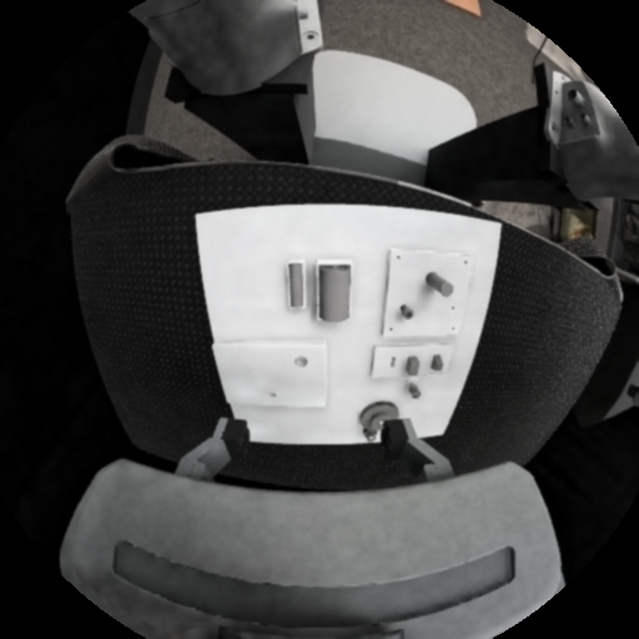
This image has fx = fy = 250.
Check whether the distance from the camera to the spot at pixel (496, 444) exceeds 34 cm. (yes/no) yes
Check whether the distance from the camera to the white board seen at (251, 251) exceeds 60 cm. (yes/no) no
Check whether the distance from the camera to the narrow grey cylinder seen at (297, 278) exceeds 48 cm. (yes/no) no
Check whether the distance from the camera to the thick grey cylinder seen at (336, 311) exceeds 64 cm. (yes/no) no
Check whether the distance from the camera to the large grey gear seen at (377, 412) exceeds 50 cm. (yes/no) no
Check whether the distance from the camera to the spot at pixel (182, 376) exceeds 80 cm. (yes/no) no
